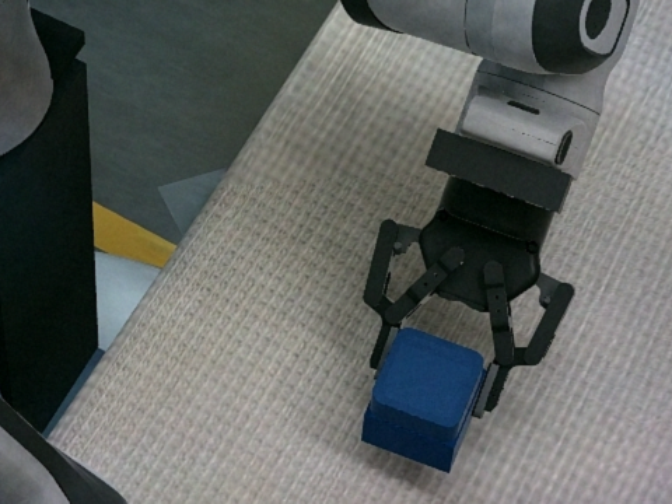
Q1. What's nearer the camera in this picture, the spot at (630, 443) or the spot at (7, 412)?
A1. The spot at (7, 412).

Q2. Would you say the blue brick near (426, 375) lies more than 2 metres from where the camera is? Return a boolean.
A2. False

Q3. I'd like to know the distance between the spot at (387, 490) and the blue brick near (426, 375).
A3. Approximately 0.10 metres.

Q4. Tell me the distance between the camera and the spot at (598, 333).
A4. Approximately 1.53 metres.

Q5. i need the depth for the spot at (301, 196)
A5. Approximately 1.57 metres.

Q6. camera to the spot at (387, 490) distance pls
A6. Approximately 1.45 metres.

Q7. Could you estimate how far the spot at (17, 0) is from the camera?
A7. Approximately 1.48 metres.

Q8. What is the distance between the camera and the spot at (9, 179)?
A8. Approximately 1.58 metres.

